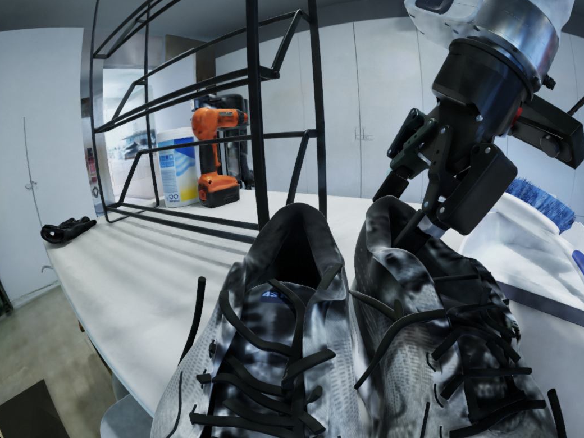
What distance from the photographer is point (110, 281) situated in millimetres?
296

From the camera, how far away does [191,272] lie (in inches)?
12.83

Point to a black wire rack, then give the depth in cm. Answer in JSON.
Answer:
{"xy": [256, 127], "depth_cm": 25.1}

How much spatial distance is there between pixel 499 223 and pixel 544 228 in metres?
0.10

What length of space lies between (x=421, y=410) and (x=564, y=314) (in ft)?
0.80

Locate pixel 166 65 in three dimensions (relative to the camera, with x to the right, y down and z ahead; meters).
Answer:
(-0.289, -0.346, 0.464)

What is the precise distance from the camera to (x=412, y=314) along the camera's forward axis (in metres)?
0.09

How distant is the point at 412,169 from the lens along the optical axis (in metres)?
0.22

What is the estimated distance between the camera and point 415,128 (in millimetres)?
223

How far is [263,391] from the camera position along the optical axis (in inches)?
3.28

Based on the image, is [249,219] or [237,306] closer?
[237,306]

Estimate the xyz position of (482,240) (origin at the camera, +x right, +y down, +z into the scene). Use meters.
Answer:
(0.278, 0.033, 0.304)

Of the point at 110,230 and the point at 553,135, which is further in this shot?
the point at 110,230

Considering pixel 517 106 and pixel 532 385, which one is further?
pixel 517 106

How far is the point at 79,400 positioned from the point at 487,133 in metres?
1.64

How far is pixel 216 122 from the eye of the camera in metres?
0.58

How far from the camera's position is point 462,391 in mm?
70

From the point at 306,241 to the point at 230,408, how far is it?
6.42 inches
